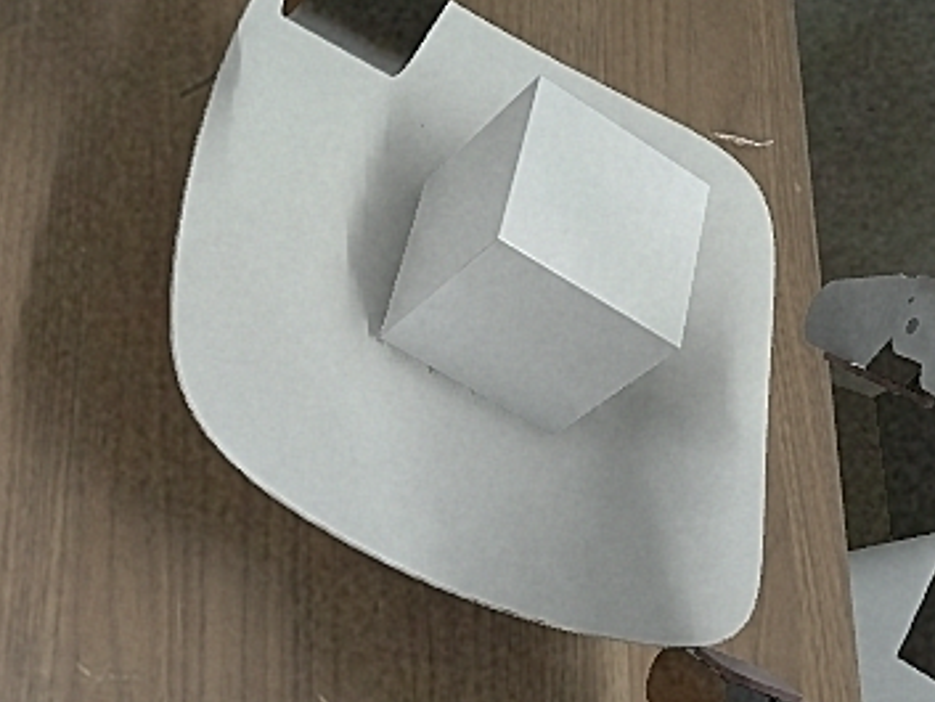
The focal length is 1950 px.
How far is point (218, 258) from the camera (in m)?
0.56
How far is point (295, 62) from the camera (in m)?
0.60
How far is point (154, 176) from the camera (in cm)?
64.1
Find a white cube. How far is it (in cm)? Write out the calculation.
Pixel: (610, 245)
Opposite edges: (474, 389), (635, 135)
Span in the image = sqrt((635 - 474)^2 + (389 - 135)^2) = 301 px
True span: about 9.1 cm
Distance = focal length * true span / span in the image = 1950 * 9.1 / 301 = 59.0 cm
